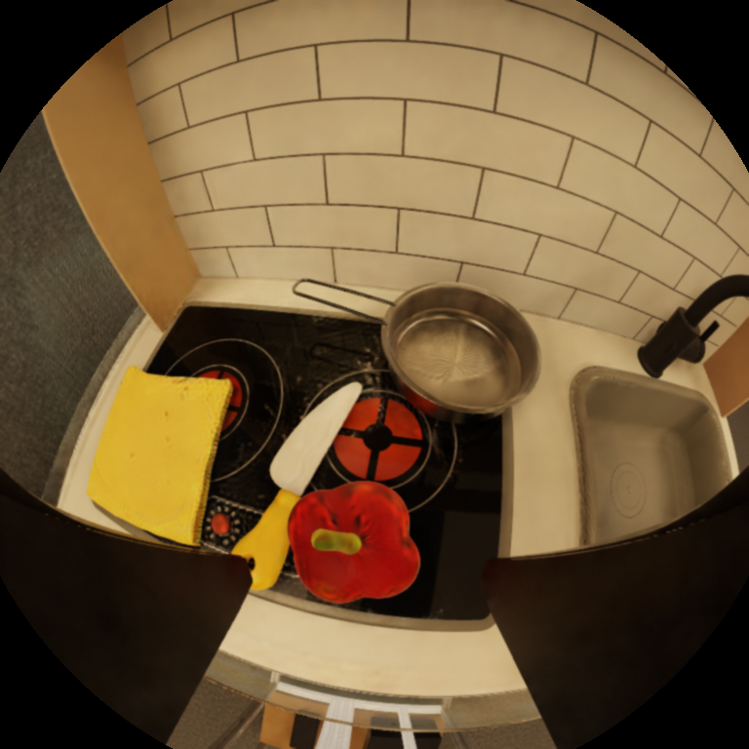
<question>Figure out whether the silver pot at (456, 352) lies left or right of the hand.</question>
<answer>Right.</answer>
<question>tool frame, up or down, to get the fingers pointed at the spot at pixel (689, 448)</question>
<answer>Down.</answer>
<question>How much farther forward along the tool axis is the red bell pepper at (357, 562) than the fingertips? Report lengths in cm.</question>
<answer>1.0 centimetres.</answer>
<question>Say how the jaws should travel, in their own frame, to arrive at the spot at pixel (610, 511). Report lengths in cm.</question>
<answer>Right 22.1 centimetres, then down 7.9 centimetres, then forward 10.7 centimetres.</answer>
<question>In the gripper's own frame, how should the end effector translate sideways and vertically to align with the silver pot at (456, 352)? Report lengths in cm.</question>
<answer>Right 5.9 centimetres, then up 6.1 centimetres.</answer>
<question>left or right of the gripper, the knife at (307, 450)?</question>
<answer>Left.</answer>
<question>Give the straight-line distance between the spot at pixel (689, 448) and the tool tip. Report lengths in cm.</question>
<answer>39.0 centimetres.</answer>
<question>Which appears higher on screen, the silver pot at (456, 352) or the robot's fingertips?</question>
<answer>The silver pot at (456, 352).</answer>
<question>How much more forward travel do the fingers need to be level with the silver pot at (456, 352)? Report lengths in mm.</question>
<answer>128 millimetres.</answer>
